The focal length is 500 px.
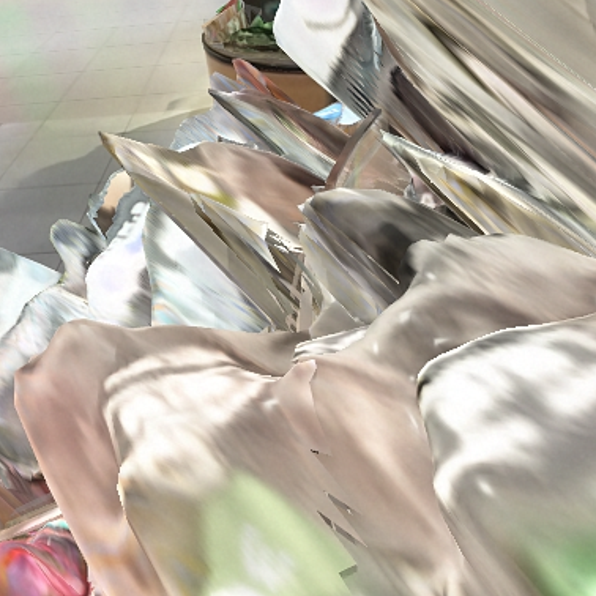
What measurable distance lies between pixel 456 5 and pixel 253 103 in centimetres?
10.5

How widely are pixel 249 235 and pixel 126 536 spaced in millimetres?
58

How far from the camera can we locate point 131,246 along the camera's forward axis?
0.17 metres

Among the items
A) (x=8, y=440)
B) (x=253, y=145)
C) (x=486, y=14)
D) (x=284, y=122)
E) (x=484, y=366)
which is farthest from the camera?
(x=284, y=122)

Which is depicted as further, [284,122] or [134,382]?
[284,122]

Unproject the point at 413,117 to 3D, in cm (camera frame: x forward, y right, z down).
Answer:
(18.0, 4.0, -6.3)

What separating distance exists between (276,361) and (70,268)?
14.0 centimetres

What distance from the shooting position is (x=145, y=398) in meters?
0.07

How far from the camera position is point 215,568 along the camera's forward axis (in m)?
0.07

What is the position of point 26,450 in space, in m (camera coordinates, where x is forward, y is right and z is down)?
(0.161, -0.090, 0.050)

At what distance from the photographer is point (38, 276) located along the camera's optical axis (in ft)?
0.65

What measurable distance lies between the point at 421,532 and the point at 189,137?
0.728ft

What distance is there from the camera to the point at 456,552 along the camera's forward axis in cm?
6.4

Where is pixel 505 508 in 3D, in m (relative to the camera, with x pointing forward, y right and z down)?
(0.053, 0.022, 0.022)

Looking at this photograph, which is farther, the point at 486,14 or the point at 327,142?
the point at 327,142

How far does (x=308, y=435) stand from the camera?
0.07m

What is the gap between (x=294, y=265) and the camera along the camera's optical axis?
0.501ft

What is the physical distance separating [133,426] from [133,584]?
23 mm

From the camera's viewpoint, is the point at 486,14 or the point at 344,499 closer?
the point at 344,499

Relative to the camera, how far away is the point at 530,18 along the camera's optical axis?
13.9 cm

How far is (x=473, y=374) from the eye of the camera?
0.06 meters

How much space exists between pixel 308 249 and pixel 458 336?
1.53 inches

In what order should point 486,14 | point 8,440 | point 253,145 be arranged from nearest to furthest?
point 486,14
point 8,440
point 253,145
